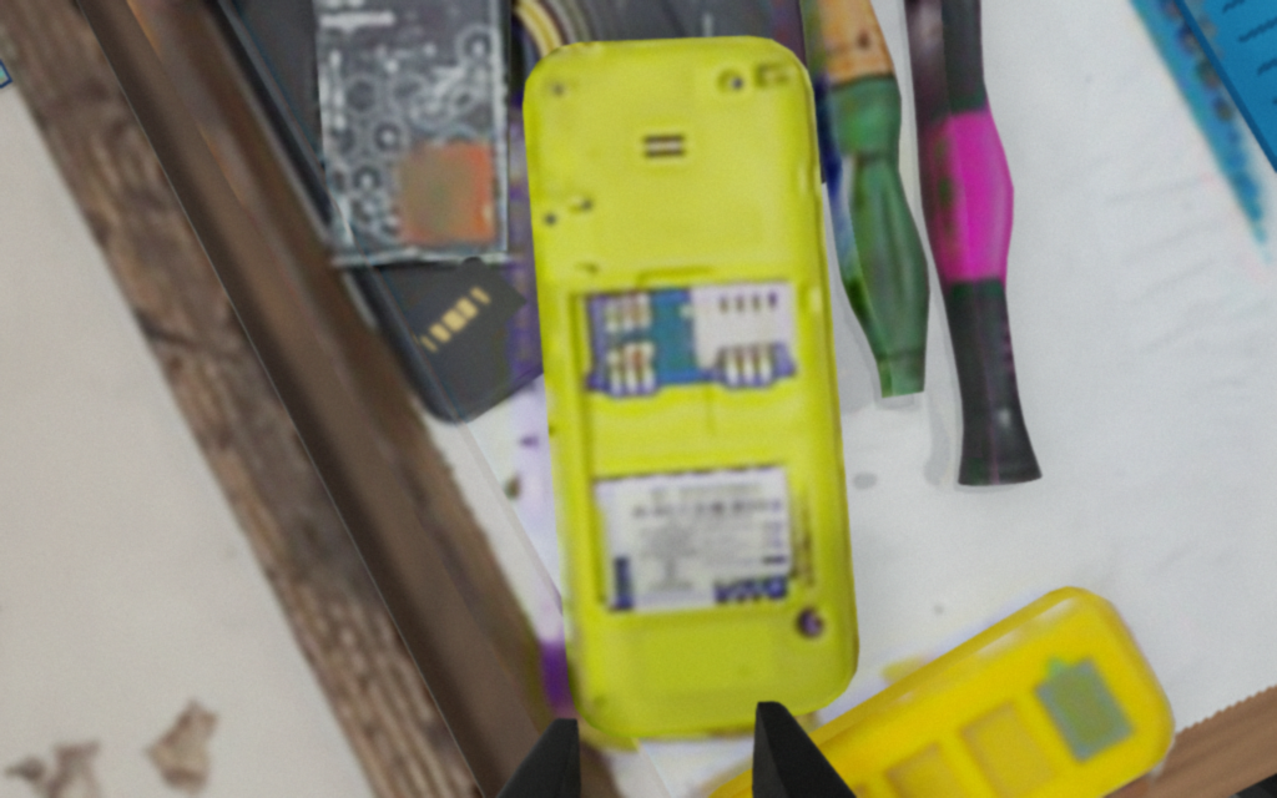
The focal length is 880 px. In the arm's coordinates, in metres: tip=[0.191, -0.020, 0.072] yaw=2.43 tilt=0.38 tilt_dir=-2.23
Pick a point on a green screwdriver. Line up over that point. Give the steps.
Green screwdriver: at (887, 262)
Going straight down, the gripper lands at: (669, 668)
Error right in the picture ~ 0.034 m
Error up in the picture ~ 0.065 m
Picture right, in the arm's axes = (cos(yaw), sin(yaw)) = (cos(2.43), sin(2.43)) = (-0.757, 0.653)
Picture up, in the arm's axes = (-sin(yaw), cos(yaw)) = (-0.653, -0.757)
Move = error right * picture right + error up * picture up = 0.034 * (-0.757, 0.653) + 0.065 * (-0.653, -0.757) = (-0.068, -0.027) m
New position = tip + move = (0.191, -0.020) + (-0.068, -0.027) = (0.123, -0.047) m
Distance to move = sqrt((-0.068)**2 + (-0.027)**2) = 0.073 m
Lined up before the move (within 0.02 m)? 0.073 >= 0.02, so no
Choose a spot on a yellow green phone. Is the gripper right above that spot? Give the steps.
Yellow green phone: at (723, 374)
Going straight down, the gripper lands at: (669, 668)
Error right in the picture ~ 0.008 m
Error up in the picture ~ 0.047 m
Picture right, in the arm's axes = (cos(yaw), sin(yaw)) = (cos(2.43), sin(2.43)) = (-0.757, 0.653)
Picture up, in the arm's axes = (-sin(yaw), cos(yaw)) = (-0.653, -0.757)
Move = error right * picture right + error up * picture up = 0.008 * (-0.757, 0.653) + 0.047 * (-0.653, -0.757) = (-0.037, -0.030) m
New position = tip + move = (0.191, -0.020) + (-0.037, -0.030) = (0.154, -0.050) m
Distance to move = sqrt((-0.037)**2 + (-0.030)**2) = 0.048 m
Lined up (within 0.02 m)? 0.048 >= 0.02, so no
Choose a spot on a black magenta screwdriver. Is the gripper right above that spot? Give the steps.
Black magenta screwdriver: at (970, 216)
Going straight down, the gripper lands at: (669, 668)
Error right in the picture ~ 0.047 m
Error up in the picture ~ 0.072 m
Picture right, in the arm's axes = (cos(yaw), sin(yaw)) = (cos(2.43), sin(2.43)) = (-0.757, 0.653)
Picture up, in the arm's axes = (-sin(yaw), cos(yaw)) = (-0.653, -0.757)
Move = error right * picture right + error up * picture up = 0.047 * (-0.757, 0.653) + 0.072 * (-0.653, -0.757) = (-0.083, -0.024) m
New position = tip + move = (0.191, -0.020) + (-0.083, -0.024) = (0.108, -0.044) m
Distance to move = sqrt((-0.083)**2 + (-0.024)**2) = 0.086 m
Lined up (within 0.02 m)? 0.086 >= 0.02, so no
